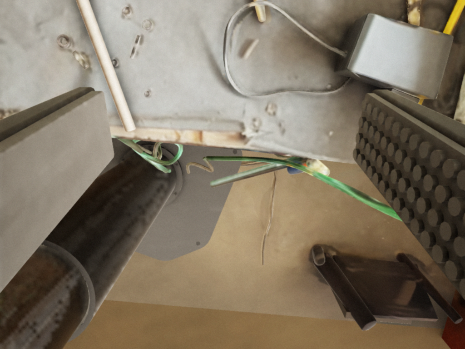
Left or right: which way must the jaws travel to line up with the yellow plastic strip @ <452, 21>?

Hmm, right.

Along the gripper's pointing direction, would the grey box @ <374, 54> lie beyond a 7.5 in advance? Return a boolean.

False

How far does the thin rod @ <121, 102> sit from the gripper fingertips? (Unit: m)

0.171 m, roughly.

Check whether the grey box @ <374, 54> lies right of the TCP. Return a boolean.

True

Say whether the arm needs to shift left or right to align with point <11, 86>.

left

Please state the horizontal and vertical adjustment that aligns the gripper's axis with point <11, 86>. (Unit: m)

You'd move 0.175 m to the left and 0.023 m down.

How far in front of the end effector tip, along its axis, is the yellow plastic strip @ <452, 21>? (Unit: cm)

The yellow plastic strip @ <452, 21>: 15.6 cm.

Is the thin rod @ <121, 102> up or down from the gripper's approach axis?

The gripper should go down.

